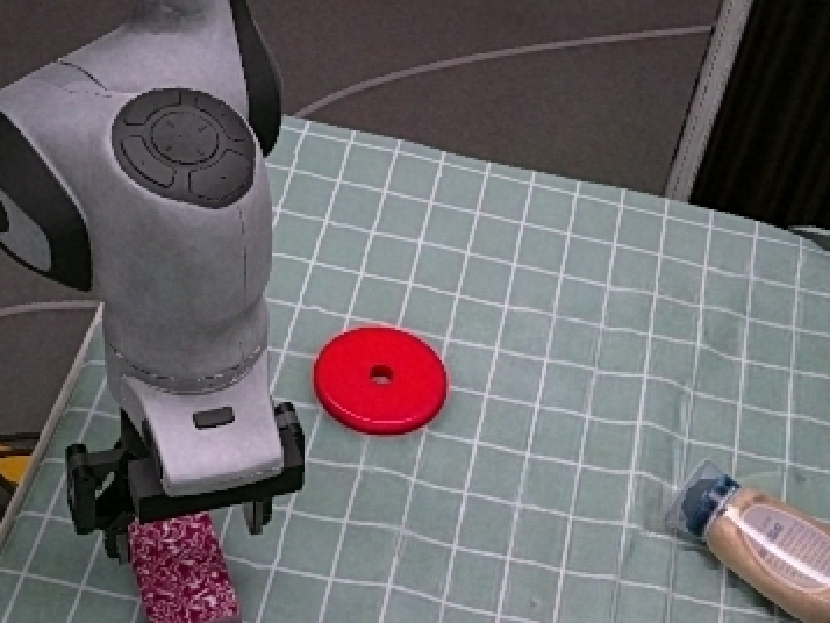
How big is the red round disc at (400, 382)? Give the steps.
Physical size ≈ 9.8 cm
Opposite edges: (314, 382), (448, 382)
Size in the image = 448 - 314 = 134 px
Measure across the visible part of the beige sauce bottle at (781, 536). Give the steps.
Physical size ≈ 6.1 cm
Opposite edges: (750, 583), (798, 511)
Size in the image = √((798 - 750)² + (583 - 511)²) = 87 px
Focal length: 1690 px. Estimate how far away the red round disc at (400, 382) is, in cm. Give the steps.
Distance from the camera = focal length × physical size / size in the image = 1690 × 9.8 / 134 = 123.6 cm
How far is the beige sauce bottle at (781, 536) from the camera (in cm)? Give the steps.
Distance from the camera = focal length × physical size / size in the image = 1690 × 6.1 / 87 = 118.5 cm
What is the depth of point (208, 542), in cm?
111.3
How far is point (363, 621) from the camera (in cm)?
111.2
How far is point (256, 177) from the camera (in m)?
0.81
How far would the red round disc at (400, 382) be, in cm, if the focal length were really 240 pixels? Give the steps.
Distance from the camera = focal length × physical size / size in the image = 240 × 9.8 / 134 = 17.6 cm
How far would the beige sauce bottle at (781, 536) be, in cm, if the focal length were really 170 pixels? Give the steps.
Distance from the camera = focal length × physical size / size in the image = 170 × 6.1 / 87 = 11.9 cm
